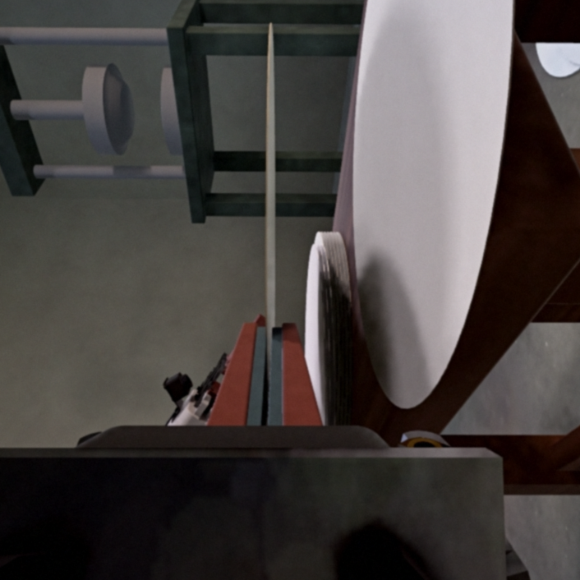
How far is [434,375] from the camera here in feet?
0.48

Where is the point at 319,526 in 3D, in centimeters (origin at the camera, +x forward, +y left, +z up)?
(2.3, -0.1, -1.1)

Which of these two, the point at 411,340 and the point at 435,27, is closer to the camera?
the point at 435,27

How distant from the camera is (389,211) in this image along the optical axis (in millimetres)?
207

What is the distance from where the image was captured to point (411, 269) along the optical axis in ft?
0.57

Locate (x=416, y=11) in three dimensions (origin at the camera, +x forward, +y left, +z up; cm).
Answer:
(16.9, -4.1, 9.1)

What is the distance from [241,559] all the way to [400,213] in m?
0.18

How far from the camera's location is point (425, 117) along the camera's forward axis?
158mm

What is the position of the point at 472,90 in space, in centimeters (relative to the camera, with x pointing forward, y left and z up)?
(12.0, -4.2, 4.6)

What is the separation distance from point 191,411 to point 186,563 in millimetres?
547

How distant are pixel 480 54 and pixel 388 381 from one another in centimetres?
12.7

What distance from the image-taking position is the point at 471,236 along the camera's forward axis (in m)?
0.12

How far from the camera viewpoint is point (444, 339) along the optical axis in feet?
0.46

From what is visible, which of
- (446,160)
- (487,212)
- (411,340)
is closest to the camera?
(487,212)

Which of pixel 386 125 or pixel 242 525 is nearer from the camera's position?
pixel 242 525

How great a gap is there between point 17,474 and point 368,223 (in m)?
0.24

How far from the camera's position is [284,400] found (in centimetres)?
11.3

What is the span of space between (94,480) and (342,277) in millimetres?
357

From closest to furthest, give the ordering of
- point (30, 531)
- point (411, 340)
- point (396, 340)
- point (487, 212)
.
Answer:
point (30, 531), point (487, 212), point (411, 340), point (396, 340)

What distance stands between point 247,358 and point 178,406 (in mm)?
464

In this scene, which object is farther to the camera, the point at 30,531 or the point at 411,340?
the point at 411,340

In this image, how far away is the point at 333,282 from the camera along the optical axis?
14.41 inches

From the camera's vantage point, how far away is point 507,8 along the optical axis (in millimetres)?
102
